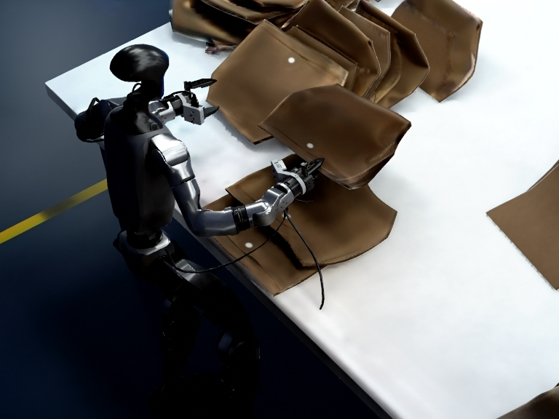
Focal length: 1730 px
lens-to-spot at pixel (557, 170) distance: 4.35 m
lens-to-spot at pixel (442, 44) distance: 4.82 m
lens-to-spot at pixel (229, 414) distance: 4.80 m
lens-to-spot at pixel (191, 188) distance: 4.20 m
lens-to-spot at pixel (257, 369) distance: 4.72 m
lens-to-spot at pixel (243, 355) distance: 4.67 m
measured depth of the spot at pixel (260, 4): 5.00 m
